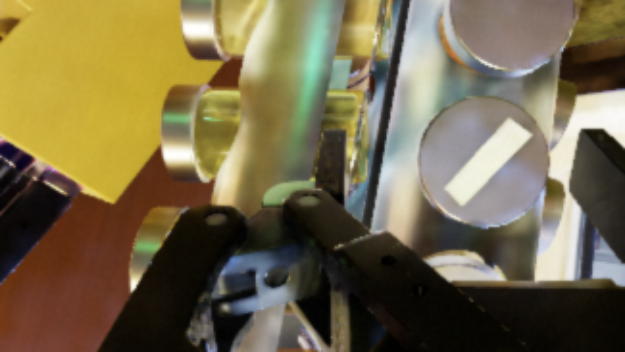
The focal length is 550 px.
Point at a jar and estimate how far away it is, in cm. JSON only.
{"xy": [210, 127], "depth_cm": 22.6}
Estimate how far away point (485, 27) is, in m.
0.193
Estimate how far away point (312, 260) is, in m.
0.116
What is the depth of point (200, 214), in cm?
11.1
